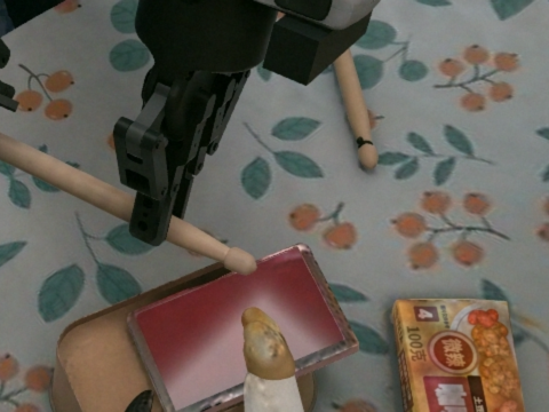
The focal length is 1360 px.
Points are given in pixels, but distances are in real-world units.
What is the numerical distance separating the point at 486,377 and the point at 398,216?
0.486ft

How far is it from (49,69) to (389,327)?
338 millimetres

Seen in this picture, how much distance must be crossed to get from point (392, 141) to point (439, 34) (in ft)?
0.37

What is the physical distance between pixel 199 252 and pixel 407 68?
1.131 feet

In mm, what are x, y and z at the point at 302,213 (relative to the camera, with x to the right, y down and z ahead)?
(21, 5, 1003)

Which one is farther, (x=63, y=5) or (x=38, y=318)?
(x=63, y=5)

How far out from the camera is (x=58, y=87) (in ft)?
3.46

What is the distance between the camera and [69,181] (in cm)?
81.6

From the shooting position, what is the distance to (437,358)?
0.92m

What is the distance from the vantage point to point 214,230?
0.99m

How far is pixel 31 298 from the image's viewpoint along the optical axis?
955 millimetres

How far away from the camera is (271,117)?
41.25 inches

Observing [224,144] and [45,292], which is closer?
[45,292]

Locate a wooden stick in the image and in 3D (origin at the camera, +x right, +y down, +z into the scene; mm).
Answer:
(349, 81), at (58, -96, 1050)

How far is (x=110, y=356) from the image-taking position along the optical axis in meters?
0.88

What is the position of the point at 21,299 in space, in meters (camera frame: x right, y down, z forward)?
(-0.178, 0.066, 0.954)

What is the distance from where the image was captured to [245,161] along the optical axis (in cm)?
102.5

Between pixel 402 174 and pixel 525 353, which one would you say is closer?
pixel 525 353
